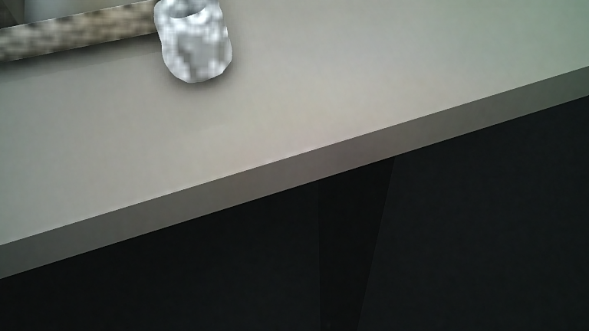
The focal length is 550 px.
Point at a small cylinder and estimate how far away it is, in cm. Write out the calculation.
Pixel: (204, 57)
Edges: (161, 45), (226, 30)
Span in pixels = √((226 − 161)² + (45 − 30)²) = 67 px
True span ≈ 1.8 cm
Depth = focal length × true span / span in pixels = 550 × 1.8 / 67 = 14.8 cm
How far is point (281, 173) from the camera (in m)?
0.15
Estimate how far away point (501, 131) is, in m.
1.03
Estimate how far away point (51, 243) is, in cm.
14.6
